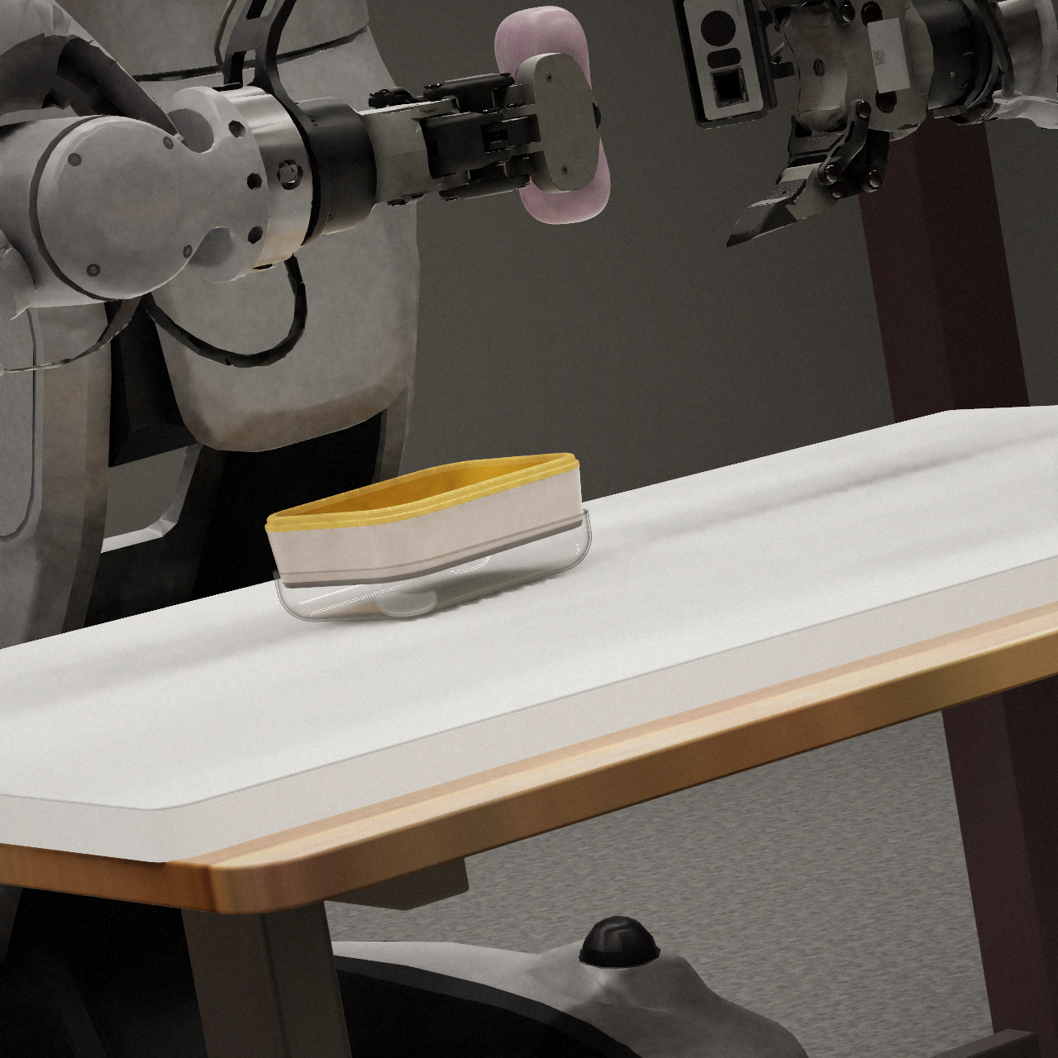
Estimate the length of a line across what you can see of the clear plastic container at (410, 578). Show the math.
Real span ≈ 14.1 cm
Opposite edges: (281, 604), (590, 544)
Span in the image = √((590 − 281)² + (604 − 544)²) = 315 px
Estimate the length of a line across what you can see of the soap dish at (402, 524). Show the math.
Real span ≈ 14.1 cm
Opposite edges: (274, 557), (579, 469)
Span in the image = √((579 − 274)² + (557 − 469)²) = 317 px
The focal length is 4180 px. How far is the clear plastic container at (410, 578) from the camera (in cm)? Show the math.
Distance = focal length × real span ÷ span in the image = 4180 × 14.1 ÷ 315 = 187.1 cm
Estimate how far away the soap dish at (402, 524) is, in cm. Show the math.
Distance = focal length × real span ÷ span in the image = 4180 × 14.1 ÷ 317 = 185.9 cm
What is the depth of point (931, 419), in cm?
224.7
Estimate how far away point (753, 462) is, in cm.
218.7
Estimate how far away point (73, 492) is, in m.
2.166
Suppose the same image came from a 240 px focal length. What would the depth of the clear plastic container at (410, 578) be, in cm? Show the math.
Distance = focal length × real span ÷ span in the image = 240 × 14.1 ÷ 315 = 10.7 cm
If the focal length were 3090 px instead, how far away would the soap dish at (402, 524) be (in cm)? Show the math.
Distance = focal length × real span ÷ span in the image = 3090 × 14.1 ÷ 317 = 137.4 cm
